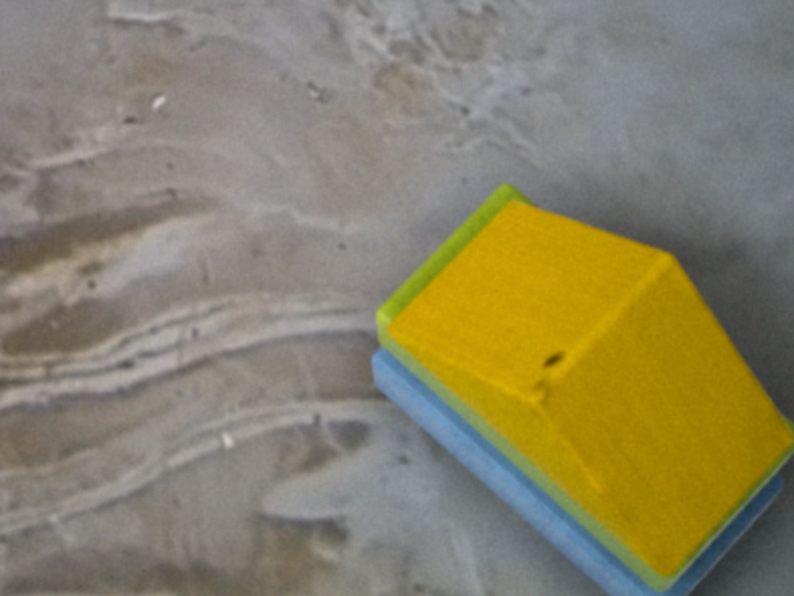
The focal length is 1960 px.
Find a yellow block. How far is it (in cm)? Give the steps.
Pixel: (625, 390)
Edge pixels: (471, 242), (748, 490)
Size in pixels = sqrt((748 - 471)**2 + (490 - 242)**2) = 372 px
Physical size ~ 5.3 cm
Distance from the camera = focal length * physical size / size in pixels = 1960 * 5.3 / 372 = 27.9 cm
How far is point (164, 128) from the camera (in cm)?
33.8
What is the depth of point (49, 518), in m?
0.319
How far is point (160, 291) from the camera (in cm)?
32.9
